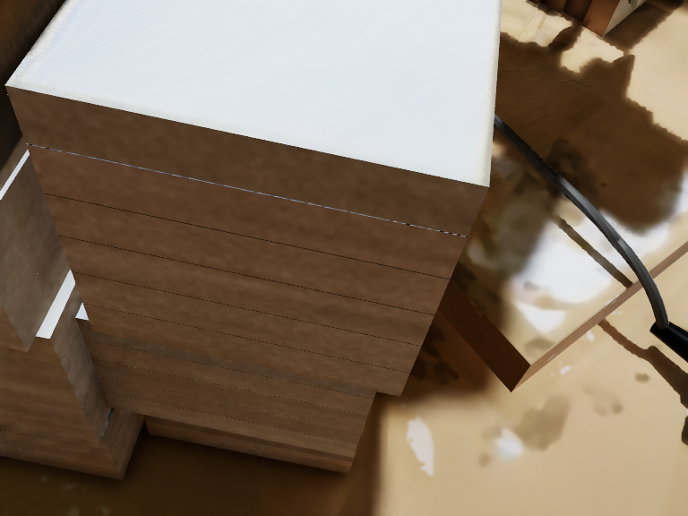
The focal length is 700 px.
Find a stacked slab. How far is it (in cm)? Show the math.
Pixel: (225, 281)
Edges: (64, 253), (428, 330)
Apparent size = sqrt((428 - 64)^2 + (330 - 253)^2) = 372 px
Physical size: about 10.4 cm
Distance = focal length * physical size / apparent size = 700 * 10.4 / 372 = 19.6 cm
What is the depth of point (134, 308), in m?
0.214
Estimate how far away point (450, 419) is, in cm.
38.1
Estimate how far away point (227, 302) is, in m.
0.202
